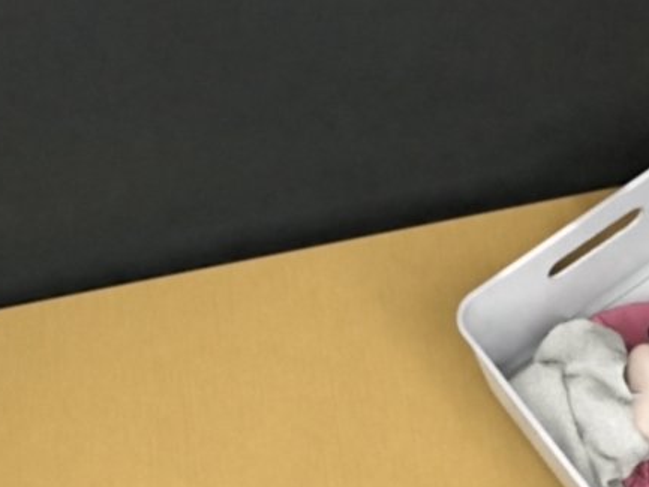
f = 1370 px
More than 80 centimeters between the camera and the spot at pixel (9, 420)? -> Yep
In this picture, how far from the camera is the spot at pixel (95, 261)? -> 144 centimeters
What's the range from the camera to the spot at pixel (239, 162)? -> 129 centimeters
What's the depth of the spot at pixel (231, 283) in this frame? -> 138 centimeters
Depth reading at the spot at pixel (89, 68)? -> 113 centimeters
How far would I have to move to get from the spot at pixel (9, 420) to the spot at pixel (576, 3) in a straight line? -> 68 centimeters
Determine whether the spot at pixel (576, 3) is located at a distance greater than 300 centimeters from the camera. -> Nope
